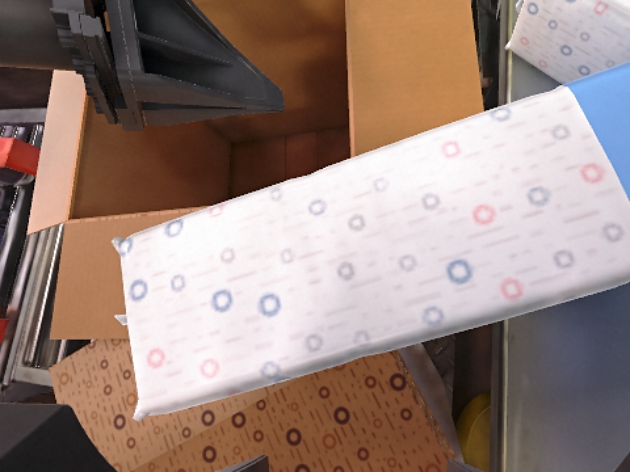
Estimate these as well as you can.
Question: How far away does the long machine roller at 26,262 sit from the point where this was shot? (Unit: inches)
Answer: 33.8in

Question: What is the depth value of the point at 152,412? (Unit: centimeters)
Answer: 15.0cm

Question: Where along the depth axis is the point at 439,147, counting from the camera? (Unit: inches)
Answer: 5.2in

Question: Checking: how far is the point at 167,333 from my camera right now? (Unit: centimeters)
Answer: 15.0cm

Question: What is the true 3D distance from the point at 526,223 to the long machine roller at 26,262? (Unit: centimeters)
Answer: 105.6cm

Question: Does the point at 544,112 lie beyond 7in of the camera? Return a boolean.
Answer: false

